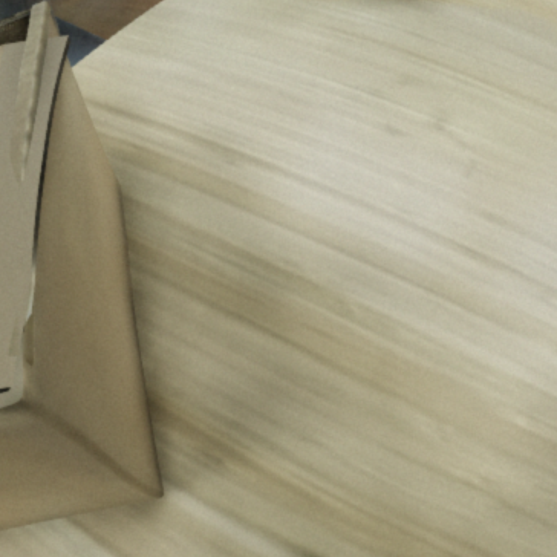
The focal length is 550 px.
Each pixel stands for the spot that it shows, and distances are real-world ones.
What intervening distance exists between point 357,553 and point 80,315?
0.121m

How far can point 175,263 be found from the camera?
0.243 meters

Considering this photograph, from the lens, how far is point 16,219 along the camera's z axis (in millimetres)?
118

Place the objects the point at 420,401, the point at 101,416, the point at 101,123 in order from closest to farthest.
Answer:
the point at 101,416 < the point at 420,401 < the point at 101,123

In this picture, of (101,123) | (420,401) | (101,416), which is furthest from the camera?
(101,123)

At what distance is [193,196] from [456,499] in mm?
180

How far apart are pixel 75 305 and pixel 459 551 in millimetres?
151

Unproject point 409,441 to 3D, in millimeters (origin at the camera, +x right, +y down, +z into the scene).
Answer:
(48, 60, 195)

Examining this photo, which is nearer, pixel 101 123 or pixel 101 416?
pixel 101 416

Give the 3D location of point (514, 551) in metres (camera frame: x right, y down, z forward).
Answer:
(0.085, 0.098, 0.169)

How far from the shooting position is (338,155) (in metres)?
0.278

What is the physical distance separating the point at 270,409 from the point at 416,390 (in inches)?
2.26

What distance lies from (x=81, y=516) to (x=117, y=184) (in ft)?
0.509

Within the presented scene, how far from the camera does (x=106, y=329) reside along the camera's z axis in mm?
174

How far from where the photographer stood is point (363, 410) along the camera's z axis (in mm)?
203

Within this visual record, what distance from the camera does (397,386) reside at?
0.208 metres

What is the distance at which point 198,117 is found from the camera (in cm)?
29.9

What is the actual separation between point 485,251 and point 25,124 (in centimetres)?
19.7

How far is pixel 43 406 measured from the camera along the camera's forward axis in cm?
10.3

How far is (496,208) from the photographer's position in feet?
0.840

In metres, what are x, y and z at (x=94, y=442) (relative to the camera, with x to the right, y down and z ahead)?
(-0.047, 0.040, 0.129)
